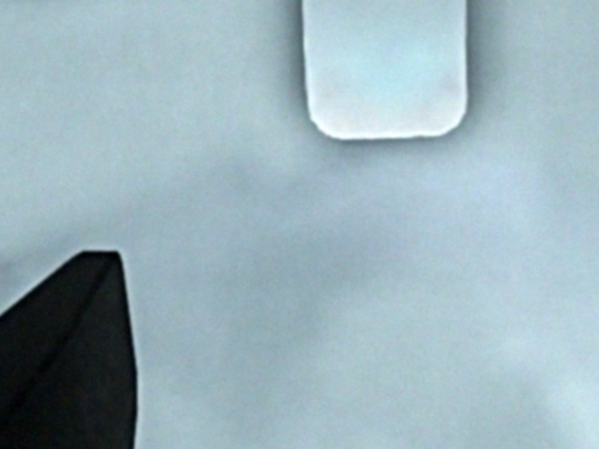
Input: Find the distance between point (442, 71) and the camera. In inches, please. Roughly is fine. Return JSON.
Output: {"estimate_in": 6}
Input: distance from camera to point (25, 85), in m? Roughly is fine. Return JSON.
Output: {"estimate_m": 0.15}
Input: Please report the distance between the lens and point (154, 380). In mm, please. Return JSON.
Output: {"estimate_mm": 156}
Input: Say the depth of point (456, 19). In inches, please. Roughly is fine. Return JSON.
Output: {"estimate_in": 5}
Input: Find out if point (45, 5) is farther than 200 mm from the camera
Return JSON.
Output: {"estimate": false}
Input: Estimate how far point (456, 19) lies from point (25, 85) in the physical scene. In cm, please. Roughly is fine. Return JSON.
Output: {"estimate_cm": 5}
